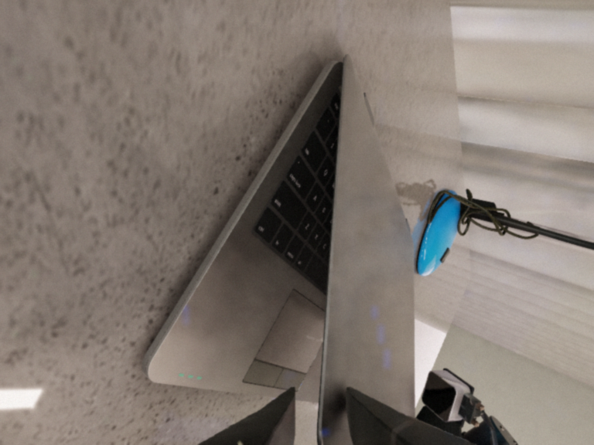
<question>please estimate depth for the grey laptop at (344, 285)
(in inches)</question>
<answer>6.9</answer>
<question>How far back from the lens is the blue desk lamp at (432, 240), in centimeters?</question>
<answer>54.7</answer>
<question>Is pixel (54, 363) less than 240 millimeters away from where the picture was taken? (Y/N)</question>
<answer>Y</answer>
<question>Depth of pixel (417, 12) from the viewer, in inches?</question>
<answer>12.3</answer>
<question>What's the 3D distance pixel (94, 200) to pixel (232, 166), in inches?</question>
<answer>2.8</answer>
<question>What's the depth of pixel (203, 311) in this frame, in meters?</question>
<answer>0.199</answer>
